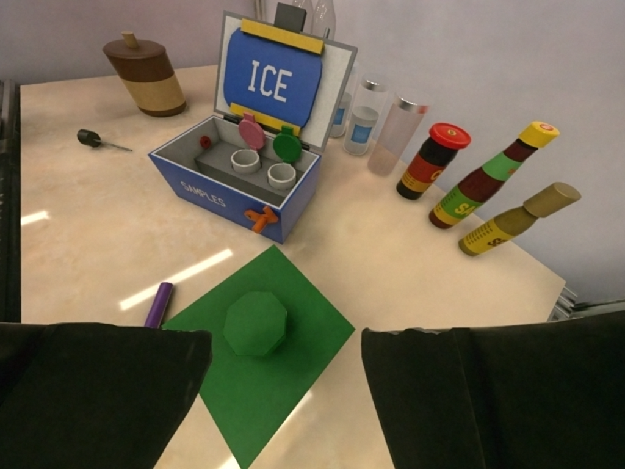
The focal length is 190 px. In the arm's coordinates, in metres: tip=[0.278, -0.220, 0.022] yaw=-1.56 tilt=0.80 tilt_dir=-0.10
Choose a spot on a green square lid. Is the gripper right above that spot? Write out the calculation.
Green square lid: pixel (253, 346)
Spot straight below the gripper: (288, 337)
Error right in the picture ≈ -0.017 m
Error up in the picture ≈ -0.006 m
Picture right, in the arm's axes = (cos(yaw), sin(yaw)) = (cos(-1.56), sin(-1.56)) = (0.011, -1.000)
Picture up, in the arm's axes = (-sin(yaw), cos(yaw)) = (1.000, 0.011)
Move = error right · picture right + error up · picture up = -0.017 · (0.011, -1.000) + (-0.006) · (1.000, 0.011) = (-0.006, 0.017) m
New position = tip + move = (0.278, -0.220) + (-0.006, 0.017) = (0.272, -0.203) m
Length of the move = √((-0.006)² + 0.017²) = 0.018 m
Lined up (within 0.02 m)? 0.018 < 0.02, so yes
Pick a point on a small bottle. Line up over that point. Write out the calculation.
Small bottle: pixel (489, 234)
Spot straight below the gripper: (288, 337)
Error right in the picture ≈ 0.311 m
Error up in the picture ≈ 0.149 m
Picture right, in the arm's axes = (cos(yaw), sin(yaw)) = (cos(-1.56), sin(-1.56)) = (0.011, -1.000)
Picture up, in the arm's axes = (-sin(yaw), cos(yaw)) = (1.000, 0.011)
Move = error right · picture right + error up · picture up = 0.311 · (0.011, -1.000) + 0.149 · (1.000, 0.011) = (0.152, -0.309) m
New position = tip + move = (0.278, -0.220) + (0.152, -0.309) = (0.430, -0.529) m
Length of the move = √(0.152² + (-0.309)²) = 0.344 m
Lined up to begin with (within 0.02 m)? 0.344 ≥ 0.02, so no
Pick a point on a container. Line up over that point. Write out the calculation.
Container: pixel (287, 147)
Spot straight below the gripper: (288, 337)
Error right in the picture ≈ -0.020 m
Error up in the picture ≈ 0.277 m
Picture right, in the arm's axes = (cos(yaw), sin(yaw)) = (cos(-1.56), sin(-1.56)) = (0.011, -1.000)
Picture up, in the arm's axes = (-sin(yaw), cos(yaw)) = (1.000, 0.011)
Move = error right · picture right + error up · picture up = -0.020 · (0.011, -1.000) + 0.277 · (1.000, 0.011) = (0.277, 0.023) m
New position = tip + move = (0.278, -0.220) + (0.277, 0.023) = (0.555, -0.197) m
Length of the move = √(0.277² + 0.023²) = 0.278 m
Lined up to begin with (within 0.02 m)? 0.278 ≥ 0.02, so no
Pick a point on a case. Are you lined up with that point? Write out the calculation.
Case: pixel (233, 195)
Spot straight below the gripper: (288, 337)
Error right in the picture ≈ -0.086 m
Error up in the picture ≈ 0.175 m
Picture right, in the arm's axes = (cos(yaw), sin(yaw)) = (cos(-1.56), sin(-1.56)) = (0.011, -1.000)
Picture up, in the arm's axes = (-sin(yaw), cos(yaw)) = (1.000, 0.011)
Move = error right · picture right + error up · picture up = -0.086 · (0.011, -1.000) + 0.175 · (1.000, 0.011) = (0.174, 0.088) m
New position = tip + move = (0.278, -0.220) + (0.174, 0.088) = (0.452, -0.132) m
Length of the move = √(0.174² + 0.088²) = 0.195 m
Lined up (within 0.02 m)? 0.195 ≥ 0.02, so no
